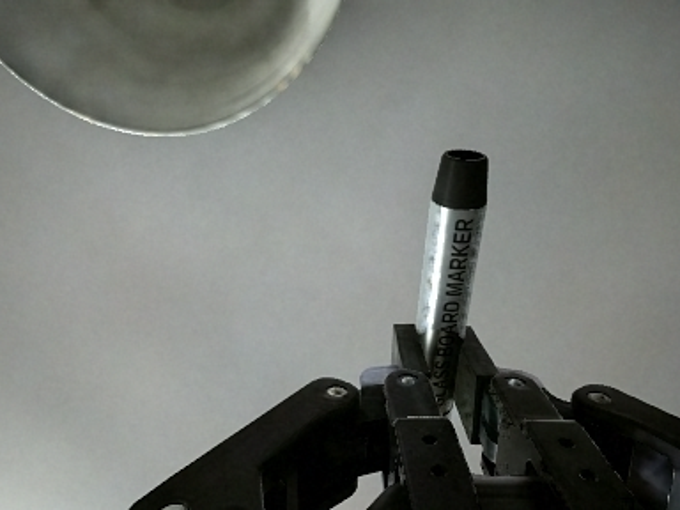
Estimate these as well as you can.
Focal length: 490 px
Prompt: Estimate how far the spot at (358, 110) lies from the marker seen at (448, 284) in the physical scene. (Unit: cm) Leave out the unit.
Response: 10.6

Prompt: Give the depth of the spot at (176, 314) relative to the camera. (Unit: cm) Leave out the unit.
Response: 26.8

Prompt: How far is the spot at (358, 110) beyond the spot at (434, 468) as seen from the camera, in cm? Leave out the unit.
Response: 12.6

Prompt: Which one is closer up, the spot at (420, 66) or the marker seen at (448, 284)?
Response: marker seen at (448, 284)

Prompt: Find the distance between the spot at (401, 509) and the spot at (411, 463). (Unit: cm) Leave out the unit.
Response: 0.8

Prompt: Answer this for the image: the spot at (411, 463) closer to the camera than the spot at (261, 353)?
Response: Yes

